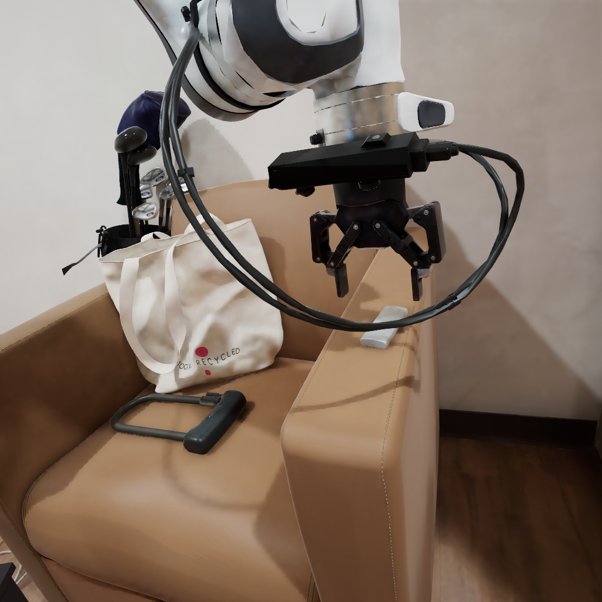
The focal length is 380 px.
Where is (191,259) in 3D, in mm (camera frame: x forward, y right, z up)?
(747, -216, 82)

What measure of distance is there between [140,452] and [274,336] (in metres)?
0.359

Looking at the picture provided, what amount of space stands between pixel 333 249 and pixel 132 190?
56.8 centimetres

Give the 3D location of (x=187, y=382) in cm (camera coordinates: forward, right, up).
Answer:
(81.7, -24.6, -17.7)

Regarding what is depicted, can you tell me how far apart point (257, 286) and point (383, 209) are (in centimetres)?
19.2

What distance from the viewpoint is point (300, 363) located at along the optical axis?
88.4cm

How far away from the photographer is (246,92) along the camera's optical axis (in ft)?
1.039

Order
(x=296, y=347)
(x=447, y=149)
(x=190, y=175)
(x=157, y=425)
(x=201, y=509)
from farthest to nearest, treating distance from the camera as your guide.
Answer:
(x=296, y=347) → (x=157, y=425) → (x=201, y=509) → (x=447, y=149) → (x=190, y=175)

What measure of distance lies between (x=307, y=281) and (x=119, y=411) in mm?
485

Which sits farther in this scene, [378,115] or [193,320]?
[193,320]

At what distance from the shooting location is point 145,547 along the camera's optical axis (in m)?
0.551

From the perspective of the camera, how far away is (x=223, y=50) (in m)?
0.286

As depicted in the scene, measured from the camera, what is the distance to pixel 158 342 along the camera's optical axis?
33.04 inches

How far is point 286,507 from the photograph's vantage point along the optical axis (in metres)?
0.527

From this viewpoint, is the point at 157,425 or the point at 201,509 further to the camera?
the point at 157,425

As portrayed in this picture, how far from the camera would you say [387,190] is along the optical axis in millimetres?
369

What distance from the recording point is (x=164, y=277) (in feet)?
2.549
